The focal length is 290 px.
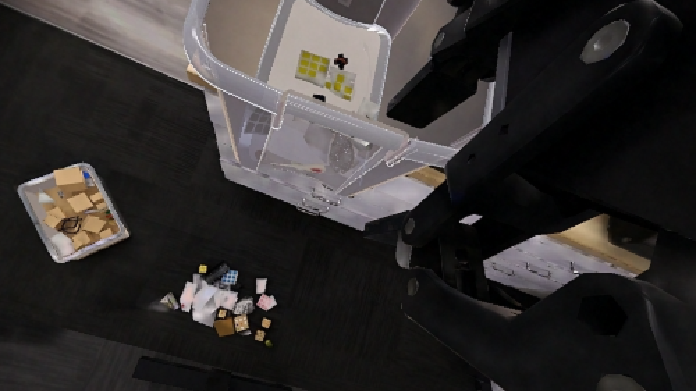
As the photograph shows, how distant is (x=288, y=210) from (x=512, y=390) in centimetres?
139.7

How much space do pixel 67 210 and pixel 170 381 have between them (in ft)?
2.563

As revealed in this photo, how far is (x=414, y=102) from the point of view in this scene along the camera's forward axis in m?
0.136

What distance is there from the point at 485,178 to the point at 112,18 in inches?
74.07

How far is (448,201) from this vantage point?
0.078 meters

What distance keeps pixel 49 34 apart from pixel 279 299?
5.112ft

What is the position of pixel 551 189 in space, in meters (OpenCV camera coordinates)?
(0.045, -0.001, 0.069)

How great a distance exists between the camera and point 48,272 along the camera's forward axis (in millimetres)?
1010

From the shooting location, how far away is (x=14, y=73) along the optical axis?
113.1 centimetres

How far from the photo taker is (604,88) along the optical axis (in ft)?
0.159

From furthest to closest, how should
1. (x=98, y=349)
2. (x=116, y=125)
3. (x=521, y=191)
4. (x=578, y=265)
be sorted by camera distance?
1. (x=116, y=125)
2. (x=98, y=349)
3. (x=578, y=265)
4. (x=521, y=191)

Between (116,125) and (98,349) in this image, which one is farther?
(116,125)

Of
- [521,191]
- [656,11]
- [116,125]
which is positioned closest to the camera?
[656,11]

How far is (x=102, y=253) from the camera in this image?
1.086 meters

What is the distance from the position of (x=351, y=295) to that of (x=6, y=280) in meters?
1.388

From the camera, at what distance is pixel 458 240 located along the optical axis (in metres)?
0.089

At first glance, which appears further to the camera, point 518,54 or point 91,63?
point 91,63

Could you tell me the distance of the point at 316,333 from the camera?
1315mm

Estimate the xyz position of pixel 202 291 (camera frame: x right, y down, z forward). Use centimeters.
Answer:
(-63.9, 42.3, 117.9)

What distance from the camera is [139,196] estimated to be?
1.179m

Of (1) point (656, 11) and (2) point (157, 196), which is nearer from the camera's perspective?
(1) point (656, 11)

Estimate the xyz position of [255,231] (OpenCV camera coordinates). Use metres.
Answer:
(-0.446, 0.179, 1.320)

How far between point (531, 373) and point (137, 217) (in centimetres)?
145.8
